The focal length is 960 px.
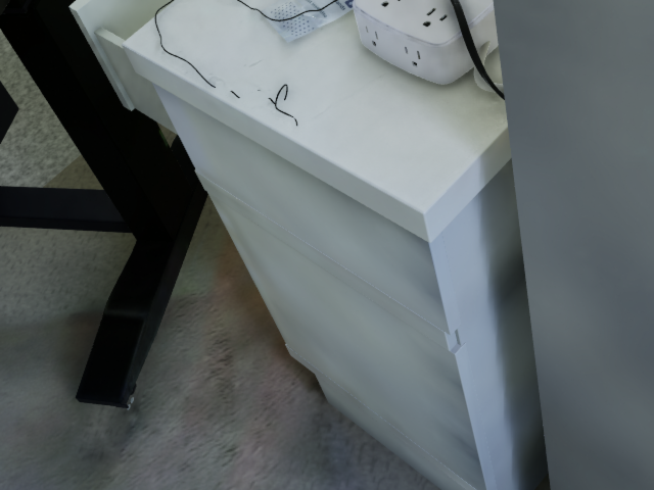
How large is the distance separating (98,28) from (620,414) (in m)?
0.64

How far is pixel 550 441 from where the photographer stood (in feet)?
3.12

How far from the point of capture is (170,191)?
4.731ft

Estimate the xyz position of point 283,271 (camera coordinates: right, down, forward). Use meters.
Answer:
(-0.048, 0.029, 1.053)

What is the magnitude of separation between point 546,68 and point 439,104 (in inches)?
7.13

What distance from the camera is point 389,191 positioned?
69.4 cm

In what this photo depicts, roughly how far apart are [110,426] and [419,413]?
0.57 m

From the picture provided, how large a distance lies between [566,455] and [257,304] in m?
0.68

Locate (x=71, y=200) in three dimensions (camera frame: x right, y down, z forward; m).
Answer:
(-0.414, -0.072, 1.552)

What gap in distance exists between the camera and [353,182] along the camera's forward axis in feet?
2.37

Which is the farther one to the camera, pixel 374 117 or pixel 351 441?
pixel 351 441

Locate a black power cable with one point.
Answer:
[475, 58]

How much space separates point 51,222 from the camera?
1545 millimetres

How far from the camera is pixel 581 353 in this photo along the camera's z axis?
775 millimetres

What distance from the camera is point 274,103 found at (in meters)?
0.78

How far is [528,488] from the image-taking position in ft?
3.99

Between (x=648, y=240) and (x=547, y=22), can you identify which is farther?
(x=648, y=240)

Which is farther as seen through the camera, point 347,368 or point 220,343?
point 220,343
